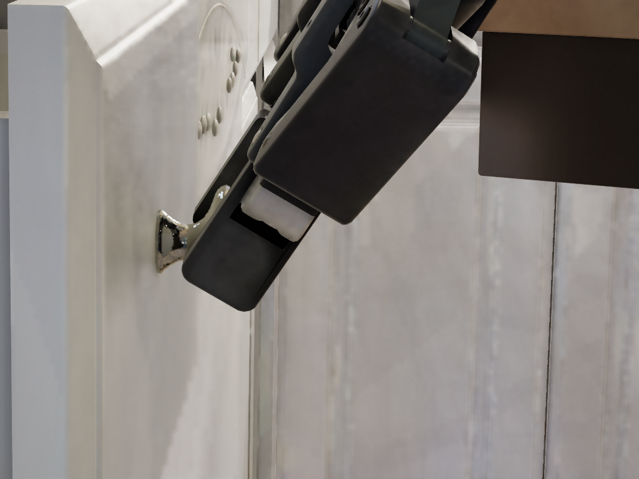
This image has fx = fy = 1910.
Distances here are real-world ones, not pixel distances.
As the crow flies, point column 239, row 93 to point column 361, row 332 is 104.7 centimeters.
The image puts point column 359, row 112 at a depth of 42.8 centimeters.
Of point column 192, row 440 and point column 361, row 332, the one nearer the lens is point column 192, row 440.
Seen from the camera, of point column 432, row 393 and point column 239, row 93 the further one is point column 432, row 393.
The z-distance from the camera to point column 287, row 284 is 213.6 centimeters.
Looking through the camera, point column 35, row 194 is about 37.4 centimeters away.
Measured in 3D, the distance from point column 35, row 194 to point column 359, row 112 is 8.6 centimeters.
